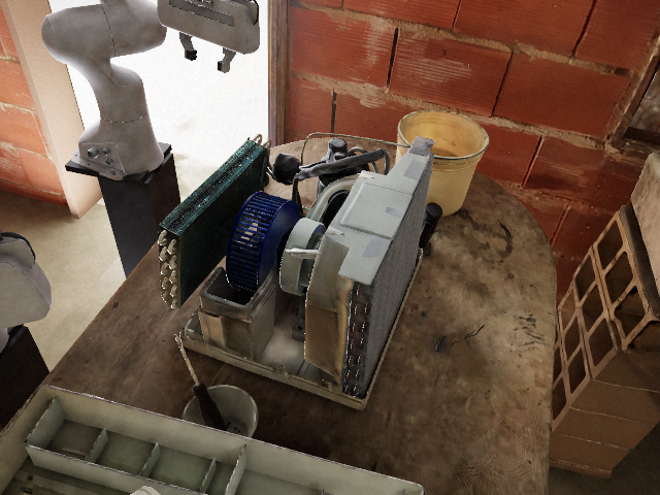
The distance from the camera to the screwdriver at (x=199, y=390) comes out to 0.88 metres.
Looking at the point at (x=364, y=219) and the point at (x=474, y=260), what sits nearer the lens is the point at (x=364, y=219).
From the lens, the point at (x=364, y=382) is about 0.97 metres away.
The point at (x=110, y=262) lies at roughly 2.31 metres from the camera.
The scene depth at the point at (x=90, y=265) is 2.29 metres.
Looking at the point at (x=454, y=260) and the point at (x=427, y=41), the one further back is the point at (x=427, y=41).
